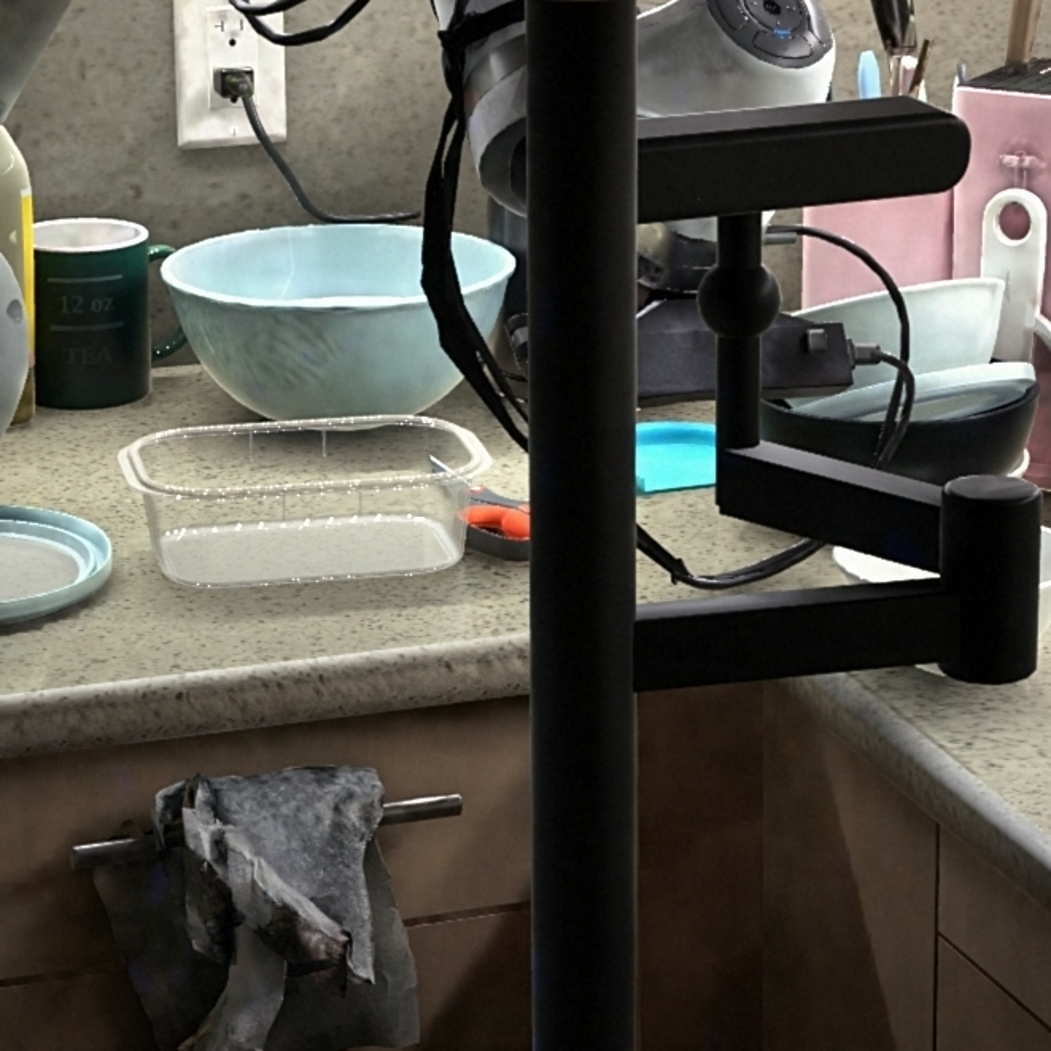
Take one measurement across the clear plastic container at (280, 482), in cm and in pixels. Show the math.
Real span ≈ 17.6 cm
Edge pixels: (144, 511), (470, 490)
Span in the image = sqrt((470 - 144)^2 + (511 - 490)^2) = 327 px
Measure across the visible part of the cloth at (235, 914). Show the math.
Real span ≈ 14.9 cm
Edge pixels: (111, 924), (395, 903)
Span in the image = sqrt((395 - 111)^2 + (924 - 903)^2) = 285 px
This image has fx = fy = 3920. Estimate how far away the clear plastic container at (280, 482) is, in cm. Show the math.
Distance = focal length * real span / span in the image = 3920 * 17.6 / 327 = 211.0 cm
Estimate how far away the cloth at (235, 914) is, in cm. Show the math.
Distance = focal length * real span / span in the image = 3920 * 14.9 / 285 = 204.9 cm
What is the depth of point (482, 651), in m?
2.025
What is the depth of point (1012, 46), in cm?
230.0
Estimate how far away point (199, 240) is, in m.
2.552
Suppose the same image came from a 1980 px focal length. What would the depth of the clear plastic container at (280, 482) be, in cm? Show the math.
Distance = focal length * real span / span in the image = 1980 * 17.6 / 327 = 106.6 cm
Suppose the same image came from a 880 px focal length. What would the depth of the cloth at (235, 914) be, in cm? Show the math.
Distance = focal length * real span / span in the image = 880 * 14.9 / 285 = 46.0 cm
